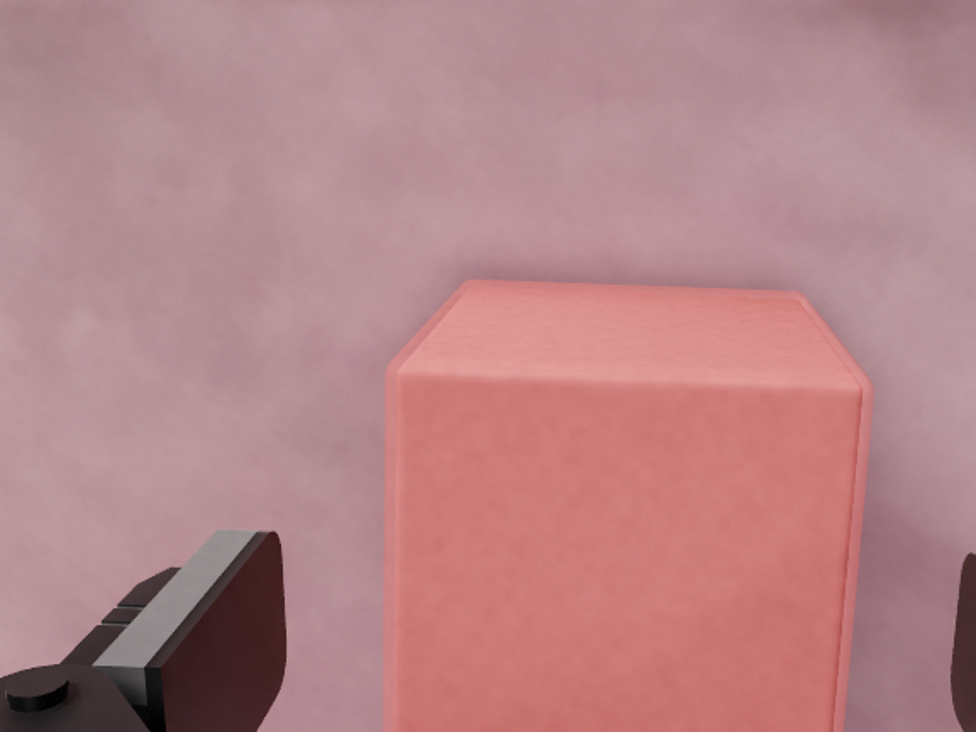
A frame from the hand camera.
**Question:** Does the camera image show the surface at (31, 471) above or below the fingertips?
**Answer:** In the camera image, the surface at (31, 471) is above the fingertips.

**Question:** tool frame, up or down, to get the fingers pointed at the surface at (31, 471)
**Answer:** You'd move down.

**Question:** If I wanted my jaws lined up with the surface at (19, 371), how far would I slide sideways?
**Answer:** Estimate: 0.126 meters left.

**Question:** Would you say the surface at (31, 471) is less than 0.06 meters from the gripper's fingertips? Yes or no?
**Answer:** no

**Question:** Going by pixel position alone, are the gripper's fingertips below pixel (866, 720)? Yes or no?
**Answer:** No.

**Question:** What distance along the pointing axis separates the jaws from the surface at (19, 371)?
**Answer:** 0.089 meters.

